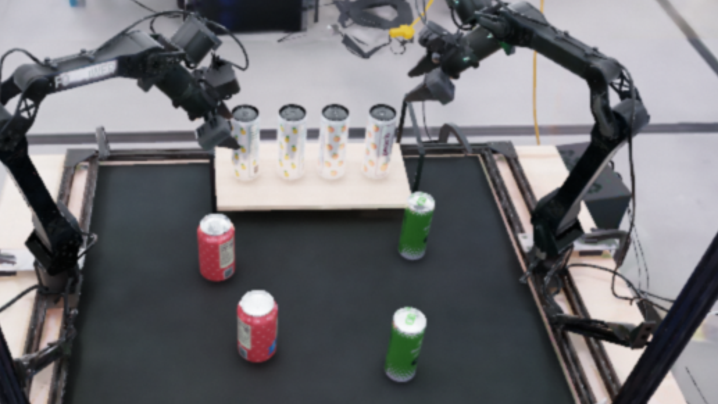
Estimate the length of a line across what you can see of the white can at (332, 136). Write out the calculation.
True size ≈ 15.7 cm
Endpoints: (329, 178), (336, 104)
Size in pixels = sqrt((336 - 329)^2 + (178 - 104)^2) = 74 px
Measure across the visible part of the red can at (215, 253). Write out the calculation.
True size ≈ 12.5 cm
Endpoints: (215, 214), (215, 280)
Size in pixels = 280 - 214 = 66 px
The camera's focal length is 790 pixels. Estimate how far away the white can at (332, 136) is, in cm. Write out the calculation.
Depth = focal length * true size / size in pixels = 790 * 15.7 / 74 = 167.6 cm
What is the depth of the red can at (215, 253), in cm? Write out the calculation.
Depth = focal length * true size / size in pixels = 790 * 12.5 / 66 = 149.6 cm
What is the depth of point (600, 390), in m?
1.34
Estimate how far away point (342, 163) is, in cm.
161.5
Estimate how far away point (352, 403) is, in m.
1.29
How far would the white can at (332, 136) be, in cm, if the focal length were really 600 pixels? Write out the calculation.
Depth = focal length * true size / size in pixels = 600 * 15.7 / 74 = 127.3 cm
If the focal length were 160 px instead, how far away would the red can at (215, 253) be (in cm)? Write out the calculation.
Depth = focal length * true size / size in pixels = 160 * 12.5 / 66 = 30.3 cm
